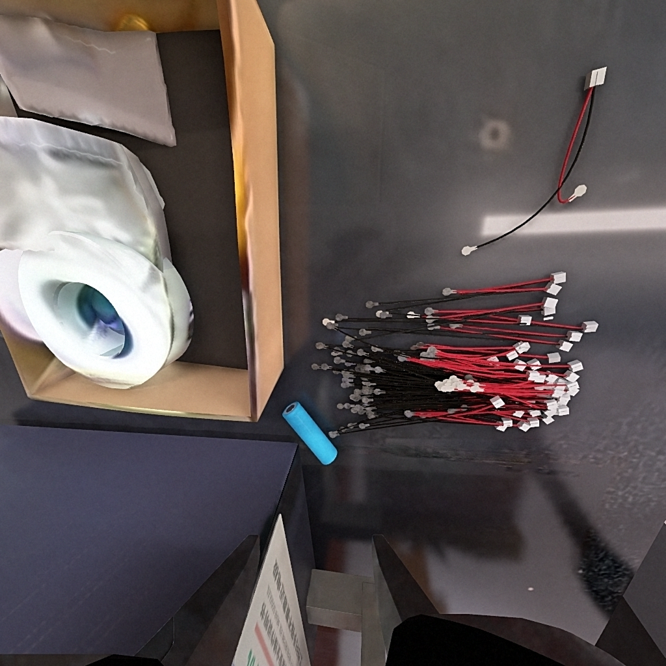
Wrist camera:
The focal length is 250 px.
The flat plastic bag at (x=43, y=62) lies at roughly 10.0 cm from the camera.
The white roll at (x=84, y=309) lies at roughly 13.4 cm from the camera.
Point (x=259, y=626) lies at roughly 12.1 cm from the camera.
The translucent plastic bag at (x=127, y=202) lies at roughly 10.9 cm from the camera.
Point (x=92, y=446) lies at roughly 19.8 cm from the camera.
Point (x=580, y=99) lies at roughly 10.6 cm from the camera.
